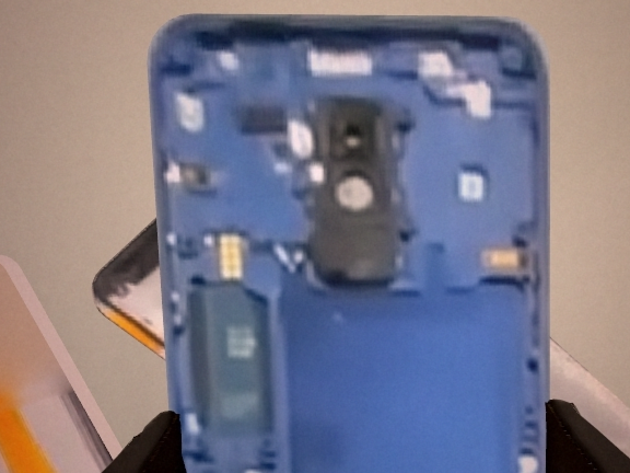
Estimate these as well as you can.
| depth to the surface at (316, 372) (m) | 0.095 |
| depth to the surface at (184, 297) (m) | 0.097 |
| depth to the surface at (533, 99) (m) | 0.089 |
| depth to the surface at (319, 349) (m) | 0.095 |
